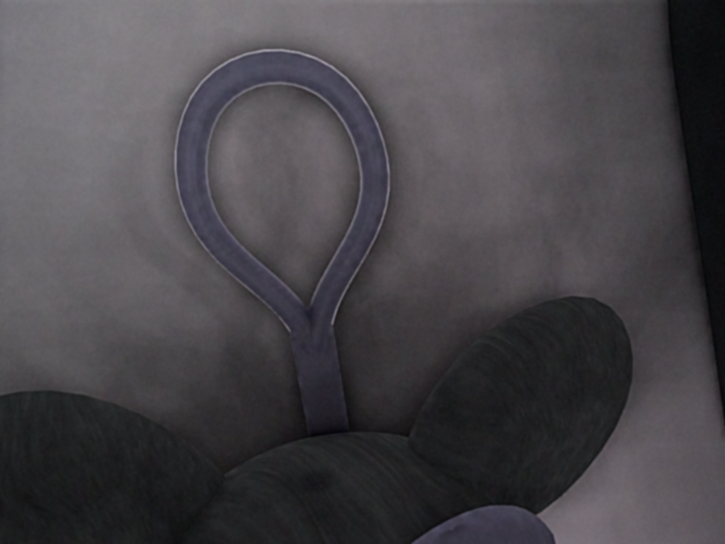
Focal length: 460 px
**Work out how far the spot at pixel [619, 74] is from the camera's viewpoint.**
74 mm

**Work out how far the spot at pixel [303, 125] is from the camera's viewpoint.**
72 mm

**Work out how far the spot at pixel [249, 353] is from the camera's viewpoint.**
81 mm

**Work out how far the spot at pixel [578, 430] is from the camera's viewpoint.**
56 mm

